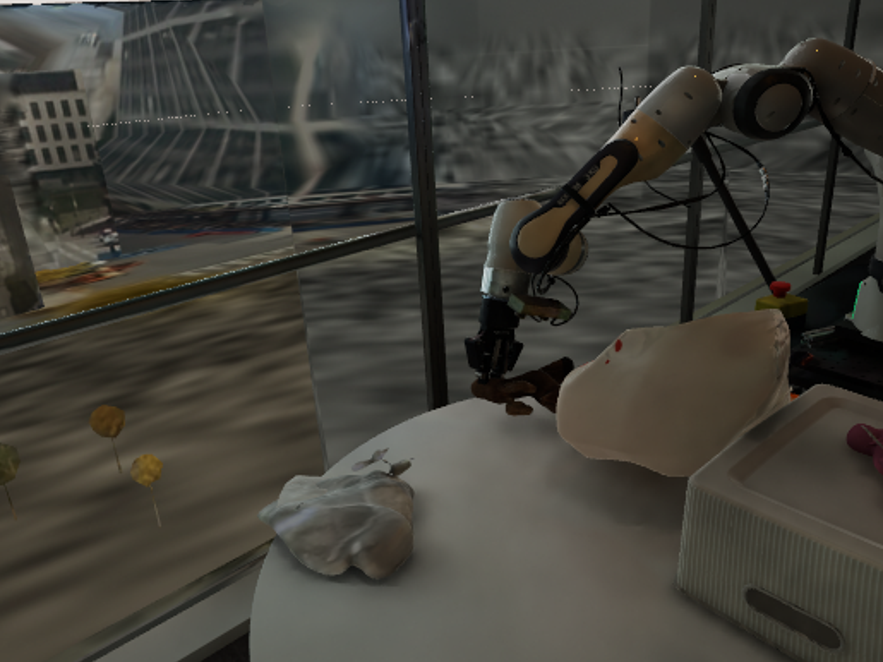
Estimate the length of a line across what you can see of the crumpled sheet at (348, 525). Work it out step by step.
Actual size: about 18.9 cm
Endpoints: (279, 536), (411, 516)
Apparent size = sqrt((411 - 279)^2 + (536 - 516)^2) = 134 px
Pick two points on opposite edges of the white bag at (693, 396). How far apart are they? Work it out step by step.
Actual size: about 31.8 cm
Endpoints: (557, 419), (788, 381)
Apparent size = sqrt((788 - 557)^2 + (419 - 381)^2) = 234 px
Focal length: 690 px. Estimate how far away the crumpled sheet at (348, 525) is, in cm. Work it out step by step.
Depth = focal length * actual size / apparent size = 690 * 18.9 / 134 = 97.3 cm
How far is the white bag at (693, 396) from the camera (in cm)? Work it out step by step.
Depth = focal length * actual size / apparent size = 690 * 31.8 / 234 = 93.8 cm
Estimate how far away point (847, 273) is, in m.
1.739
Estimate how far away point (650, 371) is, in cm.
90.9
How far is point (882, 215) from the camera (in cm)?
122.0
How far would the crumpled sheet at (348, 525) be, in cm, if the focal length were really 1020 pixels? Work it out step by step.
Depth = focal length * actual size / apparent size = 1020 * 18.9 / 134 = 143.9 cm
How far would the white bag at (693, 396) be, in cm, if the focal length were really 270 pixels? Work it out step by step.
Depth = focal length * actual size / apparent size = 270 * 31.8 / 234 = 36.7 cm
